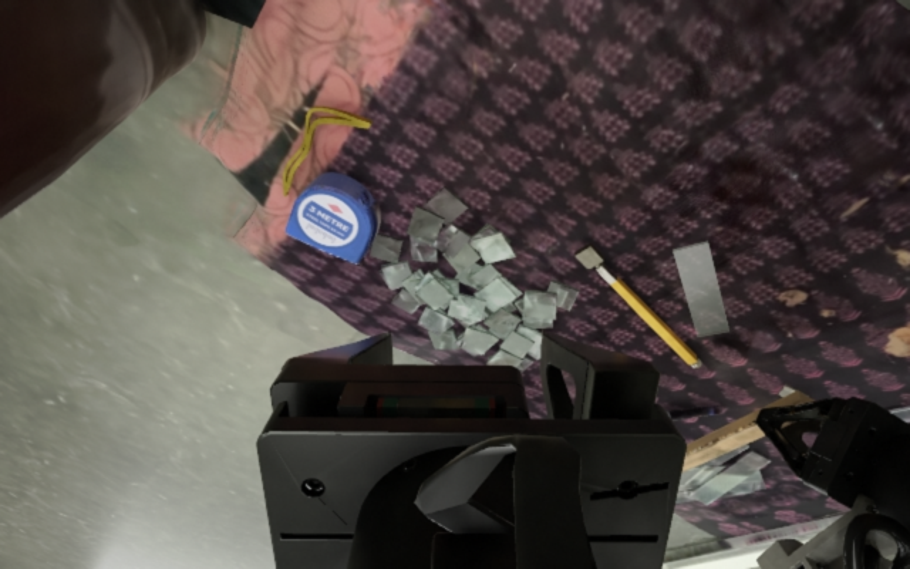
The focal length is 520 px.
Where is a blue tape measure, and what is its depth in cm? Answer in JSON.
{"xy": [351, 215], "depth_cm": 42.3}
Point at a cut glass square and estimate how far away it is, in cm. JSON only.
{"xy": [430, 231], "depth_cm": 45.0}
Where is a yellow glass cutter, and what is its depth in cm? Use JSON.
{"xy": [589, 261], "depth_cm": 43.3}
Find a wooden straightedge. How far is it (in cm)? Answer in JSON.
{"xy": [721, 443], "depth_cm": 45.3}
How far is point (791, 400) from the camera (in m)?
0.41
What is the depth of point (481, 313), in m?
0.48
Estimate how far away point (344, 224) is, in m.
0.43
